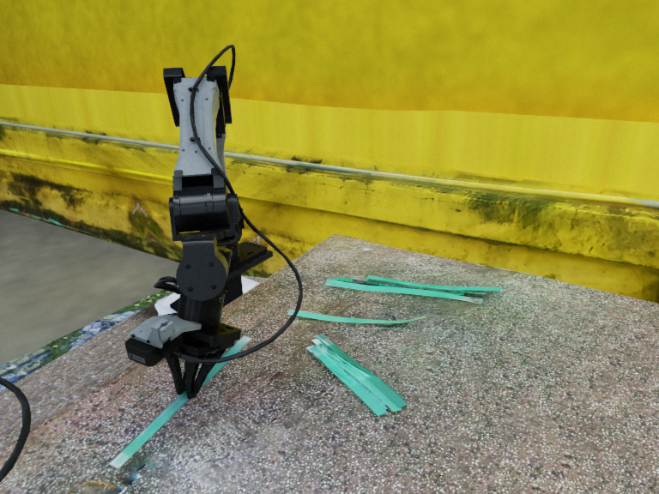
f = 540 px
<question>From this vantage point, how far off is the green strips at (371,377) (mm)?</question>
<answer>804</answer>
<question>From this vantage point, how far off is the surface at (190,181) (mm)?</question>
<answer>707</answer>
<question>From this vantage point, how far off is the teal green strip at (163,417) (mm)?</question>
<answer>696</answer>
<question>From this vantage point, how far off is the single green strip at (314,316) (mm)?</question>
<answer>970</answer>
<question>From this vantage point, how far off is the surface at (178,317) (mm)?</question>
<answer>699</answer>
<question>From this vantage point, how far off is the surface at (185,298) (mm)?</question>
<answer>696</answer>
